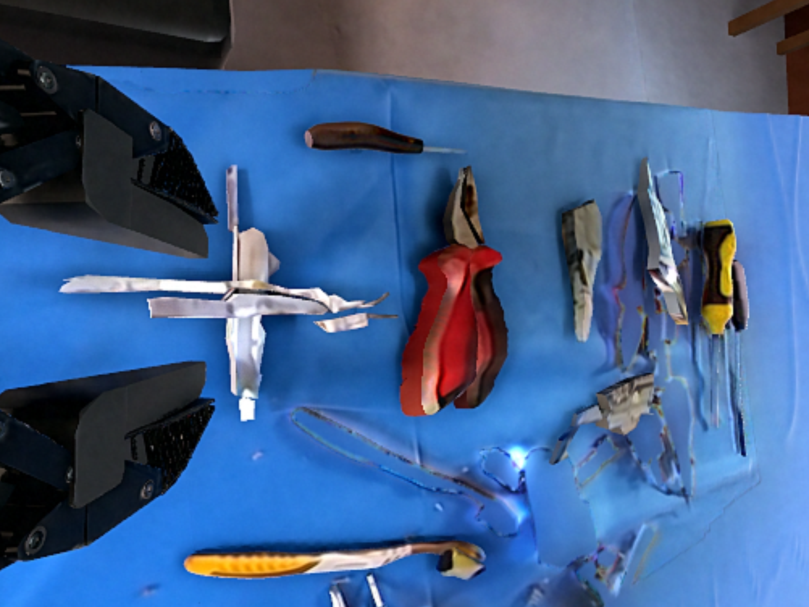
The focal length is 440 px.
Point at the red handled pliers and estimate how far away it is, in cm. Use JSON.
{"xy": [472, 336], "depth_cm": 28.7}
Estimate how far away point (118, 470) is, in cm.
12.1
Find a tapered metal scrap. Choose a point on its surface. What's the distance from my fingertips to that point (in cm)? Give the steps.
Where the fingertips would meet: pixel (201, 309), depth ≈ 19.5 cm
Tapered metal scrap: pixel (582, 234), depth ≈ 34.8 cm
Forward = object depth − fingertip depth = 34.8 − 19.5 = 15.3 cm
Right of the fingertips ≈ 23.9 cm
Down from the fingertips ≈ -5.7 cm
Straight-line distance = √(forward² + right² + down²) = √(15.3² + 23.9² + (-5.7)²) = 28.9 cm
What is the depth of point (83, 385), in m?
0.126
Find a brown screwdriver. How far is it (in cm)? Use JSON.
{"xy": [394, 144], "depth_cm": 26.3}
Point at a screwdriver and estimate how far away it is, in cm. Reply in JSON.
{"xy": [738, 299], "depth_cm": 46.6}
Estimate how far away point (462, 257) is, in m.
0.280
